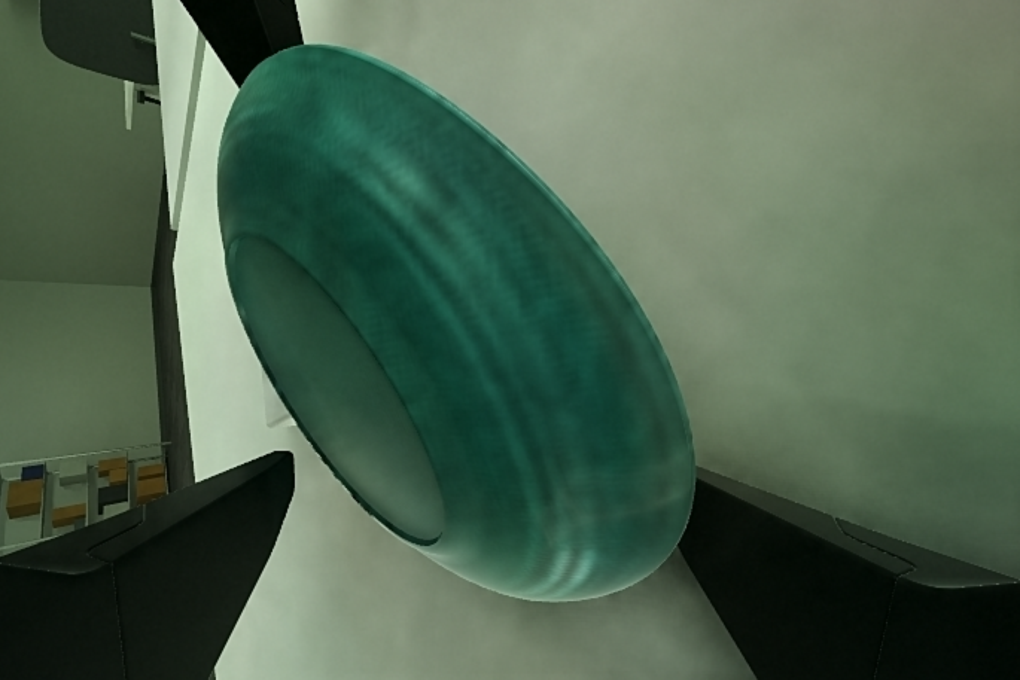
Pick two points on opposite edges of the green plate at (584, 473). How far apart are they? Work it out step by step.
True span ≈ 14.0 cm
Edge pixels: (250, 72), (634, 584)
Apparent span = √((634 - 250)² + (584 - 72)²) = 640 px
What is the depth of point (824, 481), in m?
0.089
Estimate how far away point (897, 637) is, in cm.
5.5
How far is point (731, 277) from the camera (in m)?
0.103
